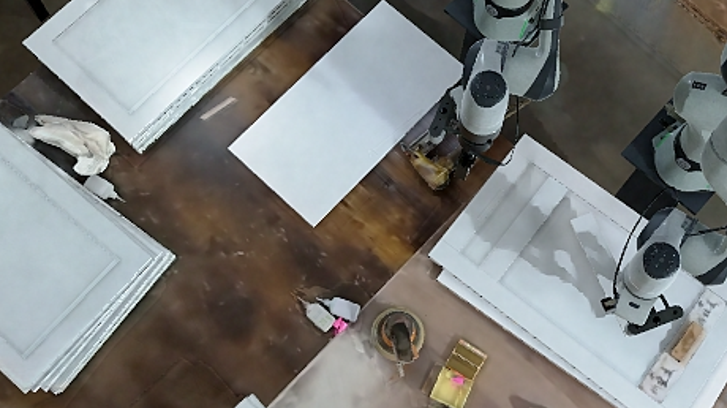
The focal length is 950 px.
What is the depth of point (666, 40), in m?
3.277
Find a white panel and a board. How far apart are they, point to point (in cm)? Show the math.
White panel: at (8, 220), depth ~ 217.1 cm
Board: at (688, 337), depth ~ 212.2 cm
Difference in the image plane ~ 155.9 cm
Depth difference = 217.1 - 212.2 = 4.9 cm
Distance = sqrt(difference in the image plane**2 + depth difference**2) = sqrt(155.9**2 + 4.9**2) = 156.0 cm
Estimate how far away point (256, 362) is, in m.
2.150
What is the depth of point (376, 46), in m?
2.413
